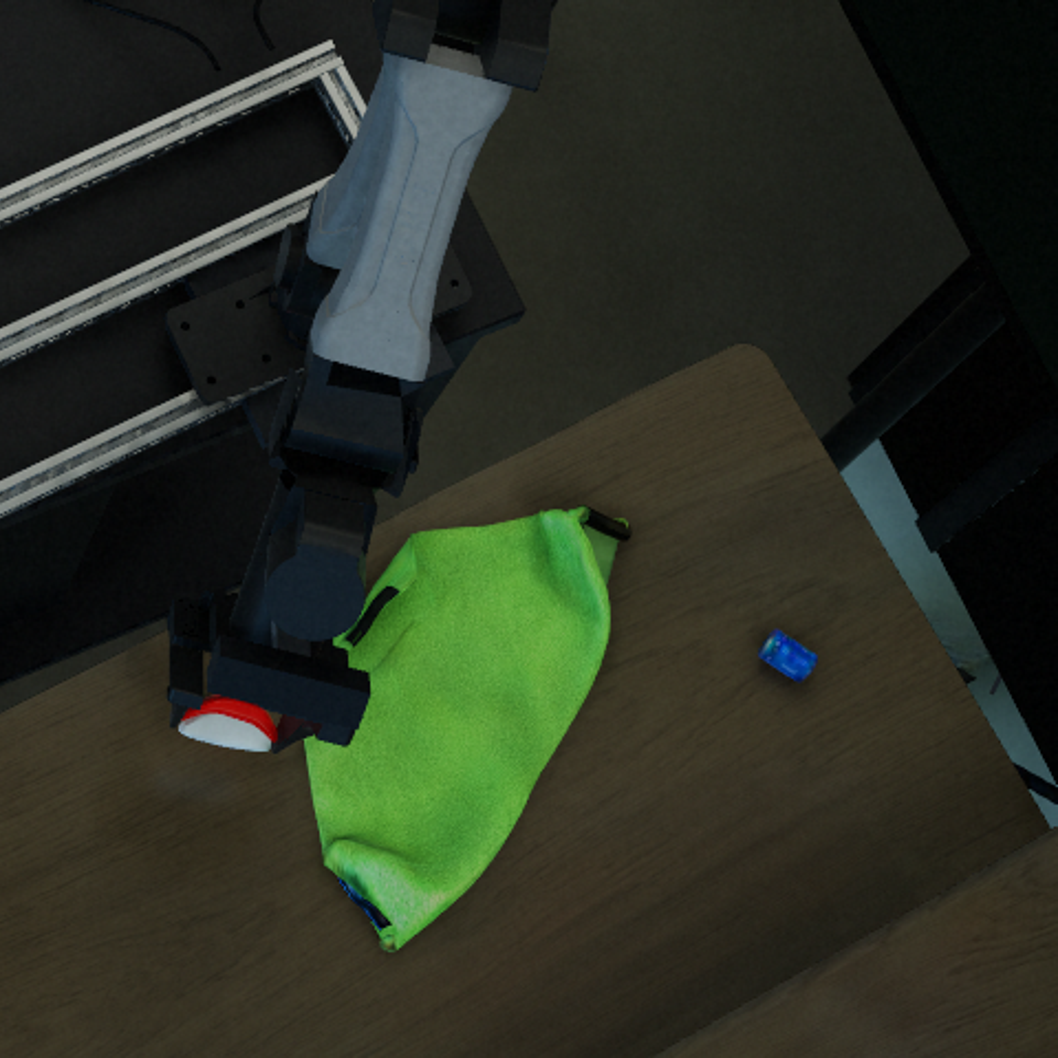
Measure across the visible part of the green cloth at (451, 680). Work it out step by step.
True span ~ 27.9 cm
Edges: (339, 881), (547, 511)
Span in pixels = sqrt((547 - 339)**2 + (881 - 511)**2) = 424 px
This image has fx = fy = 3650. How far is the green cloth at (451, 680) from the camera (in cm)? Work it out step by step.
Distance from the camera = focal length * true span / span in pixels = 3650 * 27.9 / 424 = 240.2 cm
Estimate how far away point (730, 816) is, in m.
2.354
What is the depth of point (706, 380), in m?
2.439
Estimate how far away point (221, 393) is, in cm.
235.6
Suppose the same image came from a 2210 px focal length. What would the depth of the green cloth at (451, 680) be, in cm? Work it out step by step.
Distance from the camera = focal length * true span / span in pixels = 2210 * 27.9 / 424 = 145.4 cm
